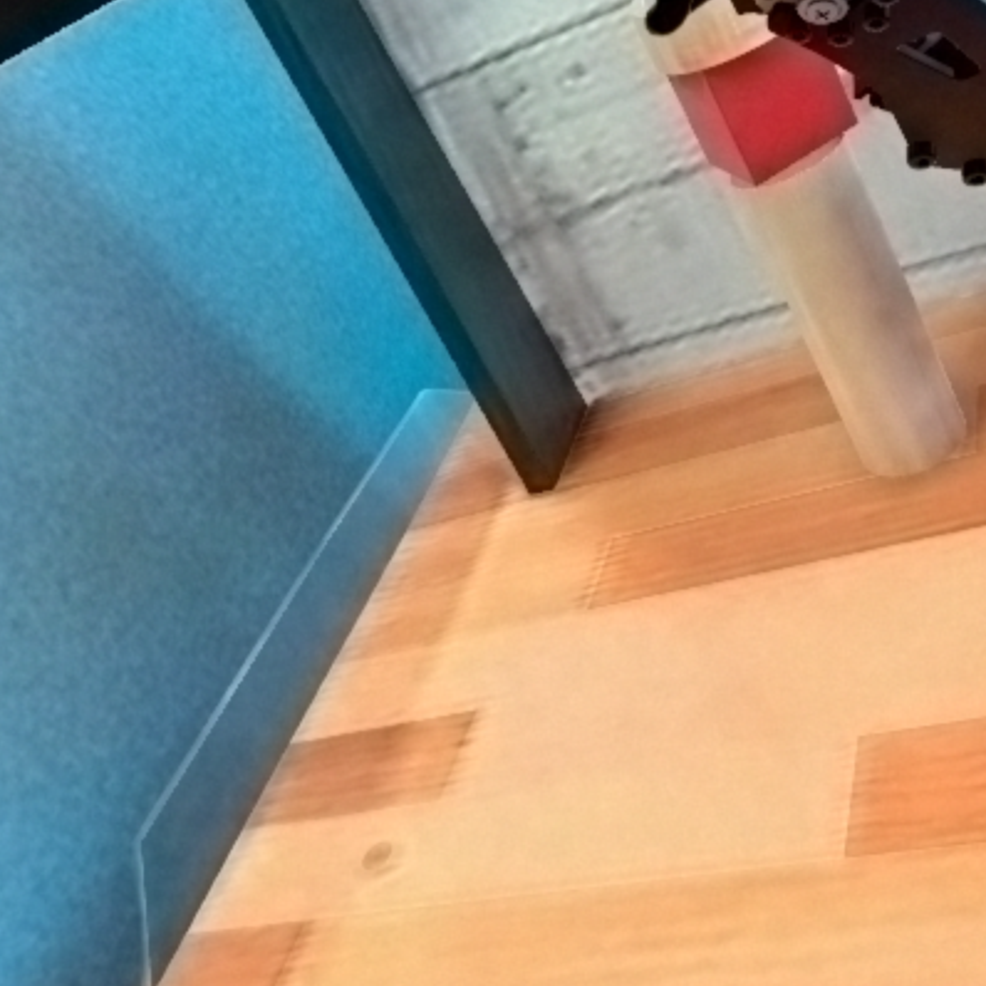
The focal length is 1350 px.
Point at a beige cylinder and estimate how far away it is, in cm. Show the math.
Position in the image: (850, 251)
Opposite edges: (802, 334), (908, 288)
Span in pixels = √((908 - 802)² + (334 - 288)²) = 116 px
Physical span ≈ 2.8 cm
Depth = focal length × physical span / span in pixels = 1350 × 2.8 / 116 = 32.6 cm
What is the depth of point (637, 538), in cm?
38.1
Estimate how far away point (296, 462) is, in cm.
51.2
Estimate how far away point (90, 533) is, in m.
0.42
